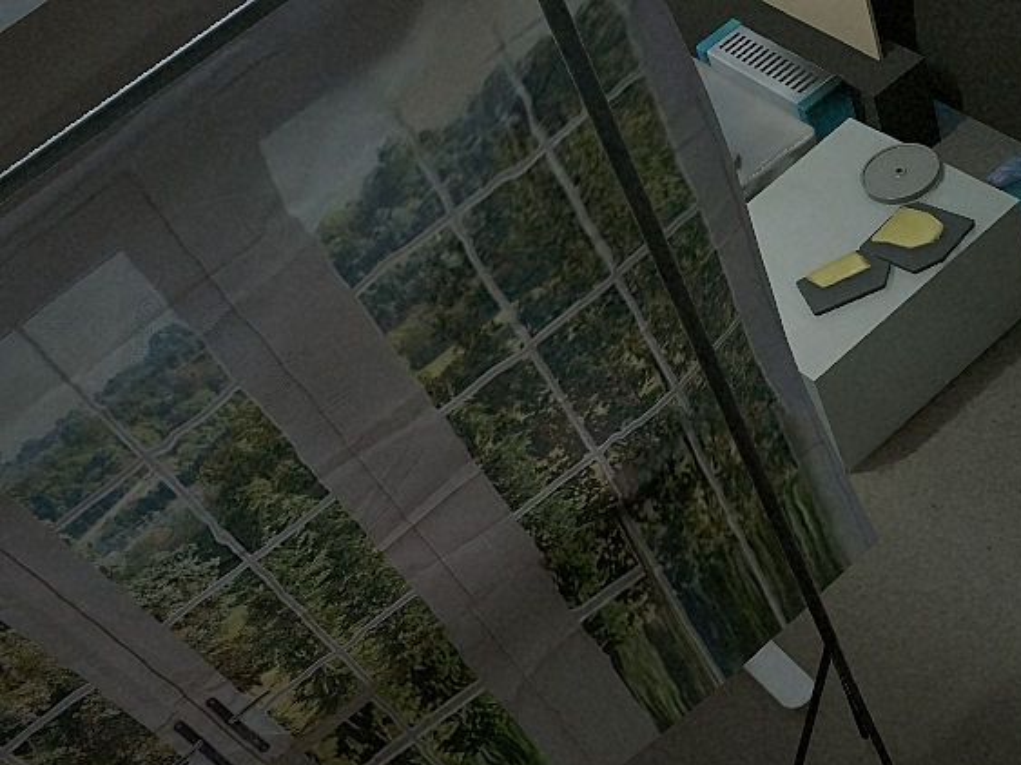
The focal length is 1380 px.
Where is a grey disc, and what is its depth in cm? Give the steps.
Position in the image: (884, 169)
Endpoints: (859, 174), (938, 174)
Apparent size = 938 - 859 = 79 px
Actual size ≈ 16.0 cm
Distance = focal length × actual size / apparent size = 1380 × 16.0 / 79 = 279.5 cm
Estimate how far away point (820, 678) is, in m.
2.205
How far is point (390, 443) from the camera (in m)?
1.570
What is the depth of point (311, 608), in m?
1.640
